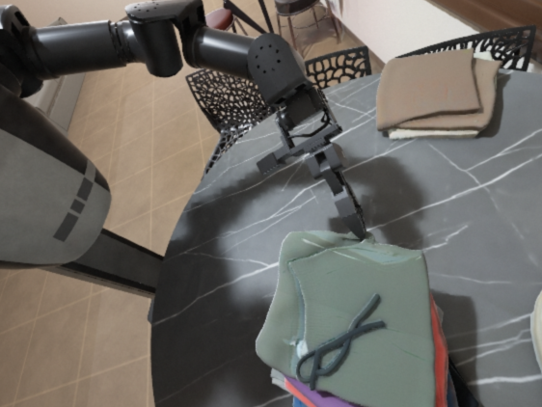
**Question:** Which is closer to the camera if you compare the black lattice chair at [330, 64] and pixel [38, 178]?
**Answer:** pixel [38, 178]

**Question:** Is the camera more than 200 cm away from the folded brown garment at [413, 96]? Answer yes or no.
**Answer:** no

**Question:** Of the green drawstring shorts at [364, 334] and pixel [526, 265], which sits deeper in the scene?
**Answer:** pixel [526, 265]

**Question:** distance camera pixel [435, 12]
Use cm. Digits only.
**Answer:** 121.9

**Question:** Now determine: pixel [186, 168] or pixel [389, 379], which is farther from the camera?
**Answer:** pixel [186, 168]

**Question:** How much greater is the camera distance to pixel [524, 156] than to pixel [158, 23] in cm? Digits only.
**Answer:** 14.0

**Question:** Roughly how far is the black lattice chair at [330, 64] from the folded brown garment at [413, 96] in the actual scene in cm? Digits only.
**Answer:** 40.8

